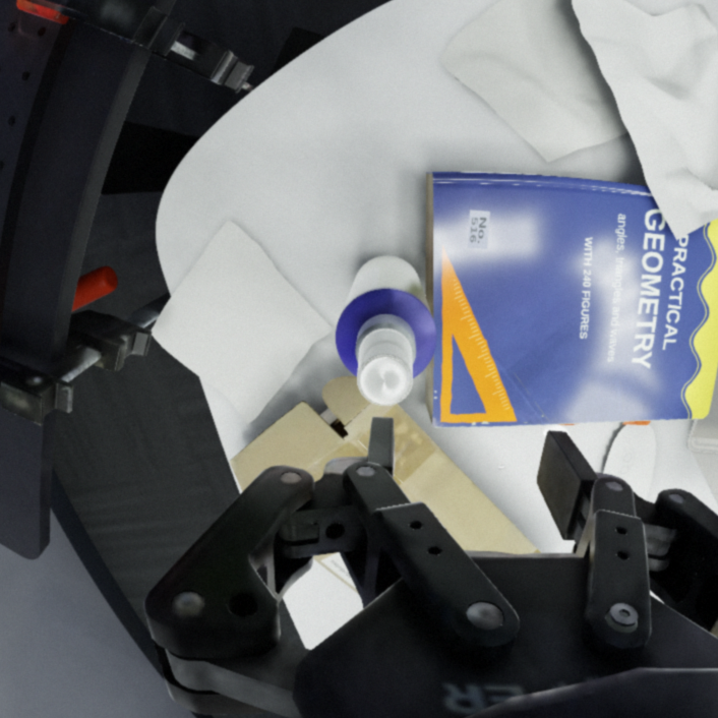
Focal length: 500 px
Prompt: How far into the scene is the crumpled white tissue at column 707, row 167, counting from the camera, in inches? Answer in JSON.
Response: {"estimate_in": 12.0}

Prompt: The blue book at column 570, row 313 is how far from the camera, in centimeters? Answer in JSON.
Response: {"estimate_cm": 32.7}

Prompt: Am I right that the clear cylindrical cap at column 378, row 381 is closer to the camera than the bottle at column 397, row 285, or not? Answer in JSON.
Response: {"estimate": true}

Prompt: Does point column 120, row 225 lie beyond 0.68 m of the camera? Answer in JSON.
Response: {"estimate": true}

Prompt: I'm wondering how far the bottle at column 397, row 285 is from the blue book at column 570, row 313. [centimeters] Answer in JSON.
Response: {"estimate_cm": 15.0}

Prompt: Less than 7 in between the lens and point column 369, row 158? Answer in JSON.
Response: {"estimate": false}

